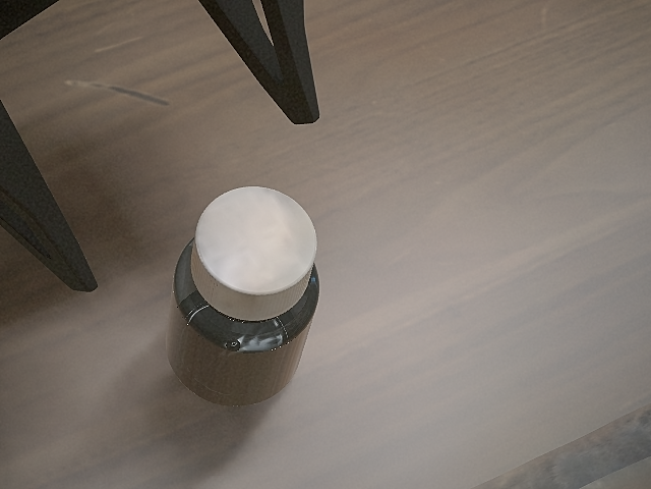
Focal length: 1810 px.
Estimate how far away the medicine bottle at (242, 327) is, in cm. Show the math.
Real span ≈ 4.5 cm
Edge pixels: (168, 311), (304, 342)
Span in pixels = √((304 − 168)² + (342 − 311)²) = 139 px
Distance = focal length × real span / span in pixels = 1810 × 4.5 / 139 = 58.6 cm
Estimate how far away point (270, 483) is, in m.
0.60
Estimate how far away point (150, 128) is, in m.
0.65
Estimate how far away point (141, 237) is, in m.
0.63
